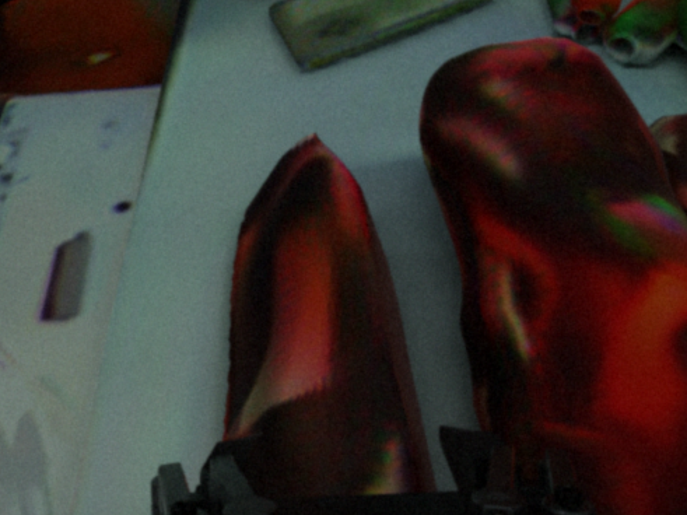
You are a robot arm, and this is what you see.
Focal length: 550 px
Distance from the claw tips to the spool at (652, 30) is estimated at forty centimetres.
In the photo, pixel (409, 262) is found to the right of the gripper.
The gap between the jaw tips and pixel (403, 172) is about twenty-two centimetres.
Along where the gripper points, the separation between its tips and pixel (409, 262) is thirteen centimetres.
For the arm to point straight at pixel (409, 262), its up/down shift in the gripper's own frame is seven centimetres up.
